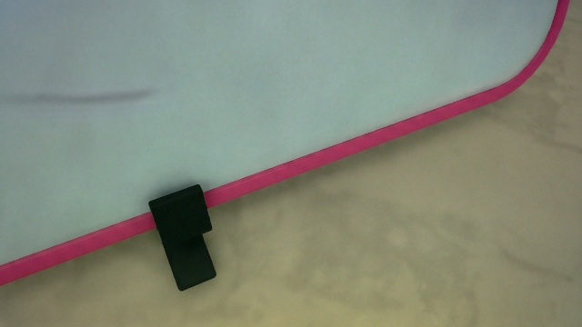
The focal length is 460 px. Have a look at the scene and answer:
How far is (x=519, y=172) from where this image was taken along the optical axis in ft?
0.63

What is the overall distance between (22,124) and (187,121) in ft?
0.12

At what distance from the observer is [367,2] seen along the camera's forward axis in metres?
0.12

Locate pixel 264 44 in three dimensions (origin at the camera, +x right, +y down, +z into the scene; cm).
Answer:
(-0.7, -2.9, 11.1)

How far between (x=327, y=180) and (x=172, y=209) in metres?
0.07

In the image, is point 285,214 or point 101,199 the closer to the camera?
point 101,199

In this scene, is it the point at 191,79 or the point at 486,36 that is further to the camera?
the point at 486,36

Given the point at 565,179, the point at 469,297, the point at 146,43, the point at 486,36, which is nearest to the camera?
the point at 146,43

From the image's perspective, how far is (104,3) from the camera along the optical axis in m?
0.09

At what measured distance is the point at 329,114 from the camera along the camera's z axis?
132 mm

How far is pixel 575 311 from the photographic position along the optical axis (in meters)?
0.18

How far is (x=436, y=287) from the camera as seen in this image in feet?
0.55

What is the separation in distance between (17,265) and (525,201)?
0.18 meters

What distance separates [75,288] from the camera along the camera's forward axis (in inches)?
5.43

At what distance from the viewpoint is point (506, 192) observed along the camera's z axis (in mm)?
186

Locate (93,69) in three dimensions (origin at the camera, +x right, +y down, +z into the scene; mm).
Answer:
(-42, -20, 96)

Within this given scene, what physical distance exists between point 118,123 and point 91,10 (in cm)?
2.5

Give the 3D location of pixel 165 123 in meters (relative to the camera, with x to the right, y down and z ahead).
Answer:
(-0.030, -0.010, 0.110)

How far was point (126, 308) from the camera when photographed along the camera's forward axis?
140 mm

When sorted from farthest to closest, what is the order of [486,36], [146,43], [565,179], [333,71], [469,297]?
[565,179] > [469,297] > [486,36] > [333,71] > [146,43]

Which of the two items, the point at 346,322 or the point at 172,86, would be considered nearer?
the point at 172,86

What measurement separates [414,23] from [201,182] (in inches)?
2.93
